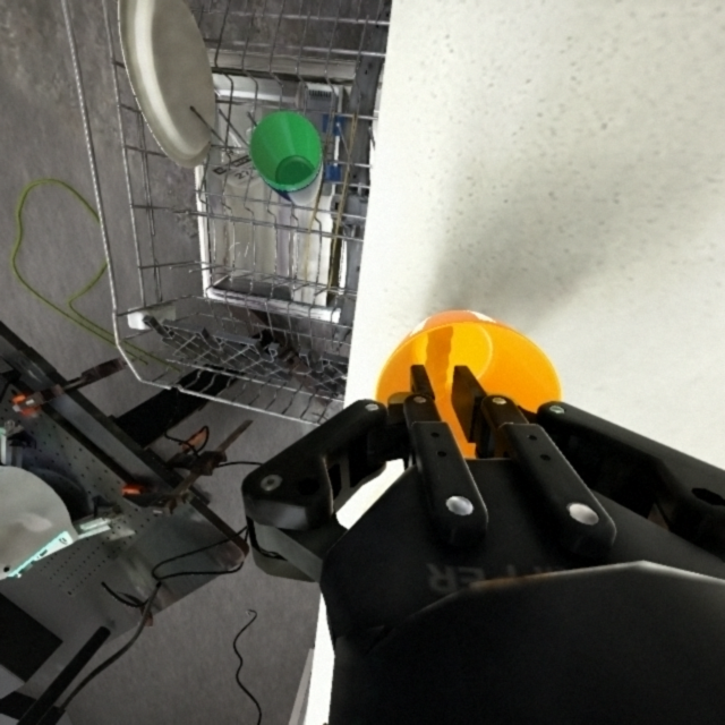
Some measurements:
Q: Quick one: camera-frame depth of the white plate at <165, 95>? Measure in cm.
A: 34.3 centimeters
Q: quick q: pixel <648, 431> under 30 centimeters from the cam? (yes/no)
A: Yes
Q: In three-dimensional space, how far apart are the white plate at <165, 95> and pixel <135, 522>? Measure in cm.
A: 61.5 centimeters
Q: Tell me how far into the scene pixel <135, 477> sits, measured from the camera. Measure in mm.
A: 538 millimeters
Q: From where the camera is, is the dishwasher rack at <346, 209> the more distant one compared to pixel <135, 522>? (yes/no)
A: No
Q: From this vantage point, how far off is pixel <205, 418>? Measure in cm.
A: 144.3 centimeters
